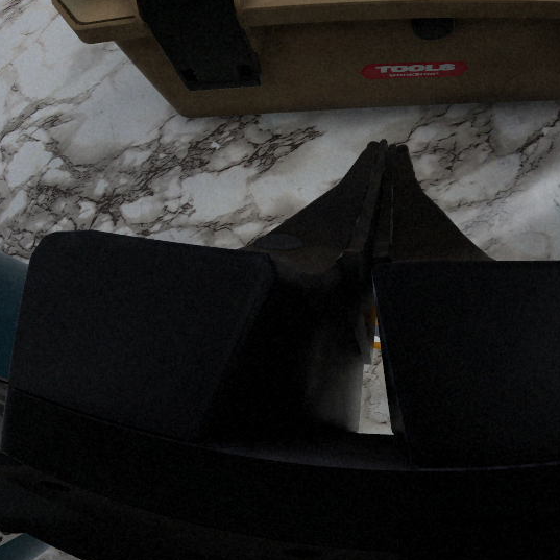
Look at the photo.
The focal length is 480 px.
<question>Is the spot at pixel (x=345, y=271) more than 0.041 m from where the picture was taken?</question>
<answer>Yes.</answer>
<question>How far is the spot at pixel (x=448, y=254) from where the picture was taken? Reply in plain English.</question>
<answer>About 0.07 m.</answer>
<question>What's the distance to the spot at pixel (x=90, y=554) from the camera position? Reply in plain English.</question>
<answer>0.03 m or so.</answer>
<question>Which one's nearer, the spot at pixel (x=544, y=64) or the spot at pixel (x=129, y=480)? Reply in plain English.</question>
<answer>The nearer one is the spot at pixel (x=129, y=480).</answer>
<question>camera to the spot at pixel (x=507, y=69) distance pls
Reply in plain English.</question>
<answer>Its depth is about 0.29 m.</answer>
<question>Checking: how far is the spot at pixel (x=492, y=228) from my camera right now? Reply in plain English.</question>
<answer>I'd say 0.34 m.</answer>
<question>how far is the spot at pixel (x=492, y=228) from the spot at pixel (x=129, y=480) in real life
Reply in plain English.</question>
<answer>Somewhere around 0.36 m.</answer>
